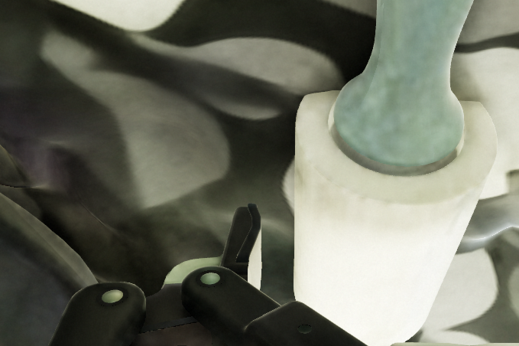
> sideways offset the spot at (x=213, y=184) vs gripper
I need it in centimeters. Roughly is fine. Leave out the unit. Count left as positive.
6
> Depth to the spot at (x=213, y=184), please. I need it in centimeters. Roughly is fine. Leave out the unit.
21
